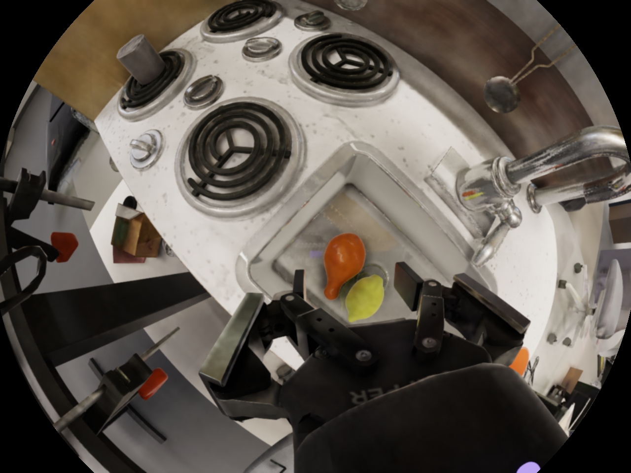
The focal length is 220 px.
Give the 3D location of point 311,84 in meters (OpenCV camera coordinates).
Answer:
(-0.004, -0.158, 0.195)

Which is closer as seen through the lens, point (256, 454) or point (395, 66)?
point (395, 66)

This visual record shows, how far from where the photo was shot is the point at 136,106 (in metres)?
0.186

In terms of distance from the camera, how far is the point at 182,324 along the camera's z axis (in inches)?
28.08

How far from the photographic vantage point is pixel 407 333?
0.082m

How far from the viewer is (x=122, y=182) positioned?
0.745 metres

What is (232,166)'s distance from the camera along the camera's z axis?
19.1cm

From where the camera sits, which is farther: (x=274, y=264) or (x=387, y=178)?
(x=274, y=264)

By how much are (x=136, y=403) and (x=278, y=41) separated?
1509 millimetres

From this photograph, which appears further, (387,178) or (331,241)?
(331,241)

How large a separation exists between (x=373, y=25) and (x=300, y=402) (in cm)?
39.6

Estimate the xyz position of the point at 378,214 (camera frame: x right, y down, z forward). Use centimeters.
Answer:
(7.9, -2.7, 26.9)

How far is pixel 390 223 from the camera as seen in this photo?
10.56 inches

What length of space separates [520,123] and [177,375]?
1.234 metres

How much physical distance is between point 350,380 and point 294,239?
0.678 feet

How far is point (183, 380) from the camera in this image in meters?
0.692

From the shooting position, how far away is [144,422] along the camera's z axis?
61.9cm
